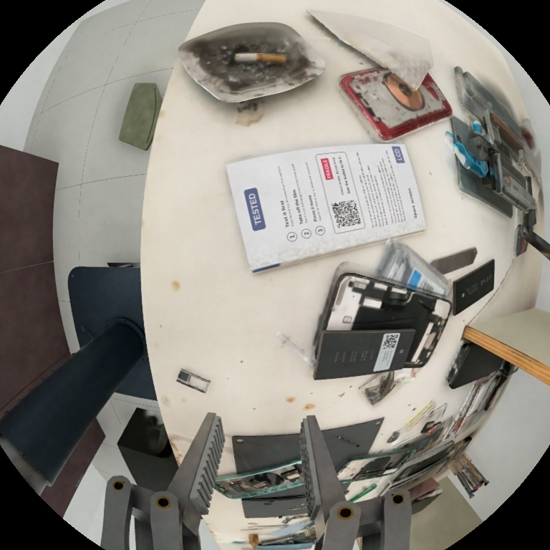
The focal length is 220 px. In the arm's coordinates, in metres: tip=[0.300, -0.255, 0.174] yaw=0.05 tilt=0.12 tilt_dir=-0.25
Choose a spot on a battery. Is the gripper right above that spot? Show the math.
Battery: at (377, 351)
Spot straight below the gripper: (255, 359)
Offset right in the image ≈ 0.106 m
Offset up in the image ≈ 0.005 m
Image right, in the arm's axes = (cos(yaw), sin(yaw)) = (cos(0.05), sin(0.05)) = (0.999, 0.050)
Image up, in the arm's axes = (-sin(yaw), cos(yaw)) = (-0.050, 0.999)
Move = offset right · image right + offset up · image up = 0.106 · (0.999, 0.050) + 0.005 · (-0.050, 0.999) = (0.106, 0.010) m
Target = tip + move = (0.300, -0.255) + (0.106, 0.010) = (0.406, -0.245) m
Distance to move = √(0.106² + 0.010²) = 0.106 m
Lined up (within 0.02 m)? 0.106 ≥ 0.02, so no
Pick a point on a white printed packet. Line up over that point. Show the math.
White printed packet: at (270, 211)
Spot straight below the gripper: (255, 359)
Offset right in the image ≈ 0.013 m
Offset up in the image ≈ 0.121 m
Image right, in the arm's axes = (cos(yaw), sin(yaw)) = (cos(0.05), sin(0.05)) = (0.999, 0.050)
Image up, in the arm's axes = (-sin(yaw), cos(yaw)) = (-0.050, 0.999)
Move = offset right · image right + offset up · image up = 0.013 · (0.999, 0.050) + 0.121 · (-0.050, 0.999) = (0.007, 0.122) m
Target = tip + move = (0.300, -0.255) + (0.007, 0.122) = (0.307, -0.133) m
Distance to move = √(0.007² + 0.122²) = 0.122 m
Already lined up (within 0.02 m)? 0.122 ≥ 0.02, so no
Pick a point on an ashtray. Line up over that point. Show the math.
Ashtray: at (215, 56)
Spot straight below the gripper: (255, 359)
Offset right in the image ≈ -0.036 m
Offset up in the image ≈ 0.272 m
Image right, in the arm's axes = (cos(yaw), sin(yaw)) = (cos(0.05), sin(0.05)) = (0.999, 0.050)
Image up, in the arm's axes = (-sin(yaw), cos(yaw)) = (-0.050, 0.999)
Move = offset right · image right + offset up · image up = -0.036 · (0.999, 0.050) + 0.272 · (-0.050, 0.999) = (-0.050, 0.270) m
Target = tip + move = (0.300, -0.255) + (-0.050, 0.270) = (0.250, 0.015) m
Distance to move = √((-0.050)² + 0.270²) = 0.275 m
Already lined up (within 0.02 m)? 0.275 ≥ 0.02, so no
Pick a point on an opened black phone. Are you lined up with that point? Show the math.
Opened black phone: at (371, 301)
Spot straight below the gripper: (255, 359)
Offset right in the image ≈ 0.097 m
Offset up in the image ≈ 0.051 m
Image right, in the arm's axes = (cos(yaw), sin(yaw)) = (cos(0.05), sin(0.05)) = (0.999, 0.050)
Image up, in the arm's axes = (-sin(yaw), cos(yaw)) = (-0.050, 0.999)
Move = offset right · image right + offset up · image up = 0.097 · (0.999, 0.050) + 0.051 · (-0.050, 0.999) = (0.094, 0.056) m
Target = tip + move = (0.300, -0.255) + (0.094, 0.056) = (0.394, -0.199) m
Distance to move = √(0.094² + 0.056²) = 0.109 m
Lined up (within 0.02 m)? 0.109 ≥ 0.02, so no
